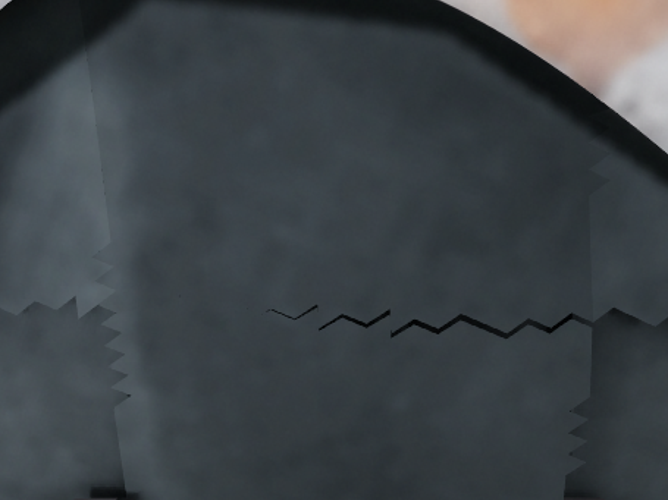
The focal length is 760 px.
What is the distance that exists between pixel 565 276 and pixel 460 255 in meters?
0.011

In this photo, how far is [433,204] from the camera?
7.5cm

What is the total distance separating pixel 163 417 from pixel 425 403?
3.0cm

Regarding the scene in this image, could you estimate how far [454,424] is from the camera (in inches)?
3.12

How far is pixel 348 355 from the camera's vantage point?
7.8 centimetres

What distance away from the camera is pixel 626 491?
0.299 feet

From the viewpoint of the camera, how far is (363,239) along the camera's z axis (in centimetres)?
7.6

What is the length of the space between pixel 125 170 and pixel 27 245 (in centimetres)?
1.4

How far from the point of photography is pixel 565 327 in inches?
3.05

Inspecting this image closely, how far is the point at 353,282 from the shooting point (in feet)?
0.251

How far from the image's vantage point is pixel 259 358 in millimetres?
81

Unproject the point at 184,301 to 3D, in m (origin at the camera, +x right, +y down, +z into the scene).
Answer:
(-0.016, 0.006, 0.081)

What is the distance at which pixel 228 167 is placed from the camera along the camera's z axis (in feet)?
0.256

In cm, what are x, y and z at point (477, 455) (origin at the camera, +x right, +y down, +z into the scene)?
(1.5, 2.2, 8.1)

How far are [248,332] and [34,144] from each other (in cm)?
3.0

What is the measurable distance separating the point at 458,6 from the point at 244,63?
0.024 metres

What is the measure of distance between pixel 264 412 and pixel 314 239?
0.069 ft

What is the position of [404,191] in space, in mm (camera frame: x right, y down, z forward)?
(7, -6, 75)
